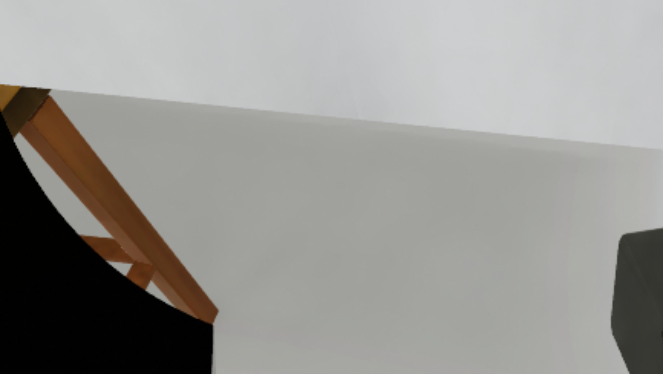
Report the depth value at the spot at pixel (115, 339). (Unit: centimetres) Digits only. 2
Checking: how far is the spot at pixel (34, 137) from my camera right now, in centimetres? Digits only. 62
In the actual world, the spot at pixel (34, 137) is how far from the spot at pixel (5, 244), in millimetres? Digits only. 656
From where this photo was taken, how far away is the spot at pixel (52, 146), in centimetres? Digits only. 62
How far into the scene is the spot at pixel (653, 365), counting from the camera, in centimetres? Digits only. 8
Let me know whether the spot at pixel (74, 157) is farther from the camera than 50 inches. no
